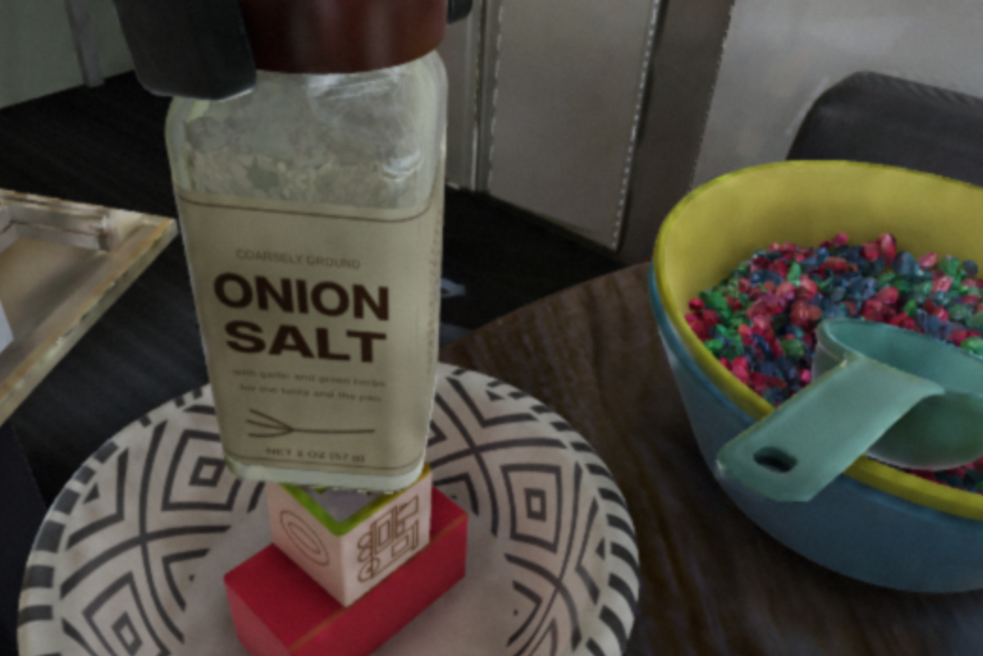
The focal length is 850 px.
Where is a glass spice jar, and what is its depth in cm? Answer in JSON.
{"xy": [321, 285], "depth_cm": 14.9}
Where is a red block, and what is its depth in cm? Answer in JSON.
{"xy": [306, 647], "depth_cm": 20.3}
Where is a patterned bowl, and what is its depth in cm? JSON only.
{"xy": [530, 592], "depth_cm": 24.3}
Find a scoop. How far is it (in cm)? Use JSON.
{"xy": [919, 389], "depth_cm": 22.7}
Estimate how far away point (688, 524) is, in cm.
28.1
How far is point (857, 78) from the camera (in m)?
1.477
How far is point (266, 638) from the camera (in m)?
0.209
